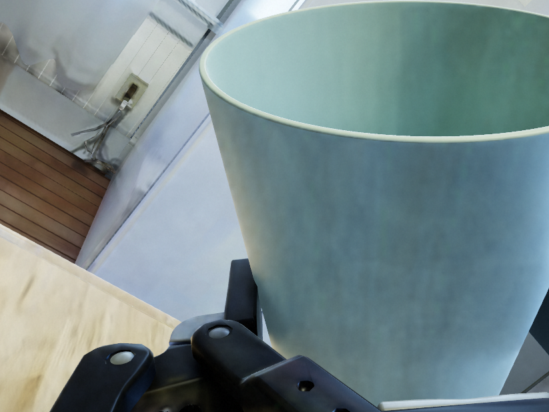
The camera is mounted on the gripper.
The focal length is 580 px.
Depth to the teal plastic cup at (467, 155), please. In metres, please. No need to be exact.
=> About 0.09 m from the camera.
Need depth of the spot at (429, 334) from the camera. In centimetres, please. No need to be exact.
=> Somewhere near 11 cm.
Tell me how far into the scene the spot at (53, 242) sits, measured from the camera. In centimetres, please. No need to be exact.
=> Somewhere near 171 cm.
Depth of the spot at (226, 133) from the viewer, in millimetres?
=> 111 mm, roughly.
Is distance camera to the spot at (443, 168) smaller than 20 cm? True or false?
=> true
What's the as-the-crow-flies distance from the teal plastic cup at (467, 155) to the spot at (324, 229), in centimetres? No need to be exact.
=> Estimated: 3 cm.
